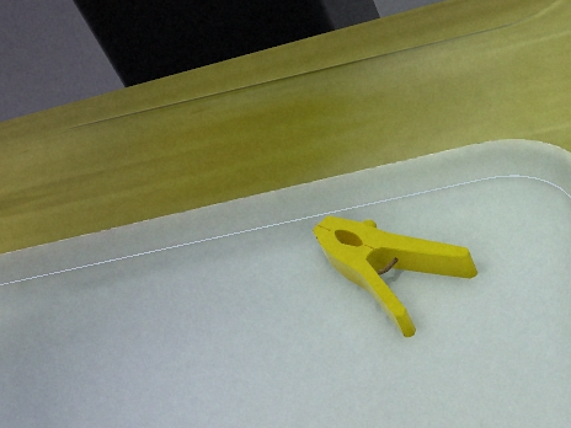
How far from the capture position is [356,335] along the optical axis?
0.308 metres

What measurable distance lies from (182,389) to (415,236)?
90 millimetres

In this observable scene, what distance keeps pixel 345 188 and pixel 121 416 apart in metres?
0.108

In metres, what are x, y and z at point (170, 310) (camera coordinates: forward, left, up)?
(0.353, 0.040, -0.034)

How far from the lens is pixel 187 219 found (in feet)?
1.223

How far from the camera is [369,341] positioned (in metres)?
0.304

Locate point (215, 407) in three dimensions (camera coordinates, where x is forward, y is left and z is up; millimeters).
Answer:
(309, 21, -59)

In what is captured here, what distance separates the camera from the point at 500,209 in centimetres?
32.4

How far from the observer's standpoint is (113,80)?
225.2 centimetres

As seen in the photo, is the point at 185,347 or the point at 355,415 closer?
the point at 355,415

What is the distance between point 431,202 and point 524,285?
0.055 metres

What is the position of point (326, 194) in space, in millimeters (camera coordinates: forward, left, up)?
(354, -14, 7)

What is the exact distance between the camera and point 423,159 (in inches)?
13.41

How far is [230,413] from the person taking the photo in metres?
0.305

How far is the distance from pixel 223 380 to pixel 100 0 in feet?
1.229

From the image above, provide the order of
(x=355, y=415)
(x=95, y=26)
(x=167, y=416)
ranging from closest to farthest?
(x=355, y=415) → (x=167, y=416) → (x=95, y=26)

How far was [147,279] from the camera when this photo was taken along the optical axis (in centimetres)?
37.1

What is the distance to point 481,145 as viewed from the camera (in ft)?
1.094

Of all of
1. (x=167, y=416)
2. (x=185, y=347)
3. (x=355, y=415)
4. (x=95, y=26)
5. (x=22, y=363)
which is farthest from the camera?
(x=95, y=26)

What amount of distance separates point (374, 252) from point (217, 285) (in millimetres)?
63

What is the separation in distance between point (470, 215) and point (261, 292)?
0.074 meters

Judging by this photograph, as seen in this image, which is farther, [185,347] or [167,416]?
[185,347]

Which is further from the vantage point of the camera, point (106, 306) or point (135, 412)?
point (106, 306)
